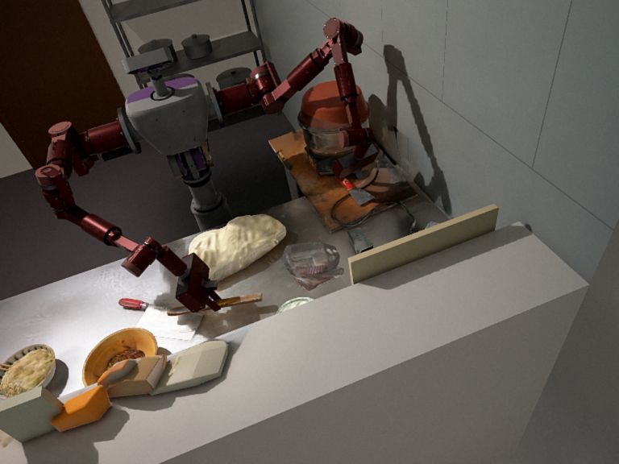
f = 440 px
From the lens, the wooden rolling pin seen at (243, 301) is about 1.39 m away.
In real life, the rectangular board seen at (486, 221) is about 0.42 m long.
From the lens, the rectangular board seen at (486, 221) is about 1.16 m away.
